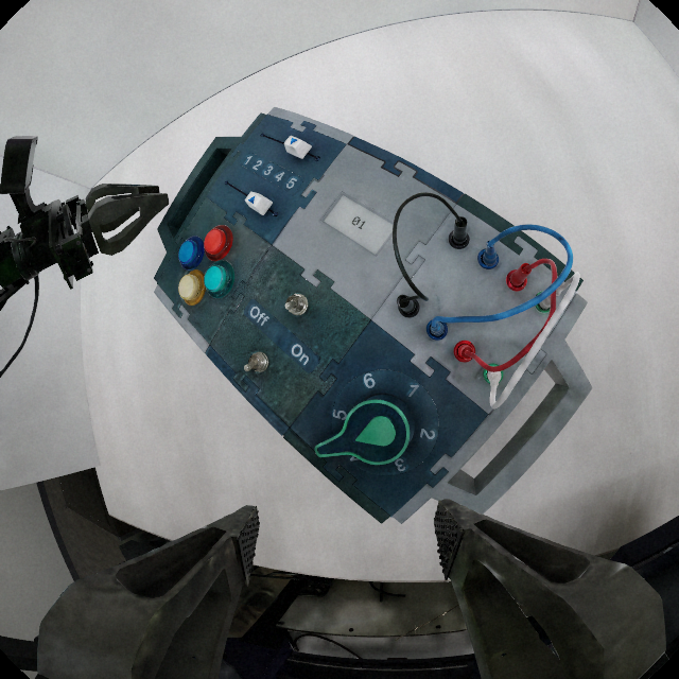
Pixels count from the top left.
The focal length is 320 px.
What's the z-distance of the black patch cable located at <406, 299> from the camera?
6.6 in
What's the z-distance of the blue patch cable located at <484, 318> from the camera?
4.5 in
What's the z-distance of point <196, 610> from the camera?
2.4 in
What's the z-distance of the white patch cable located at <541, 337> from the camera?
3.9 in
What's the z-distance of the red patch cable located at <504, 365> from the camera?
4.8 in
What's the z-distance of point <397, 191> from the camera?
8.1 in
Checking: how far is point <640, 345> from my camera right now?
8.2 in
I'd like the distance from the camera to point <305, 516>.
12.7 in
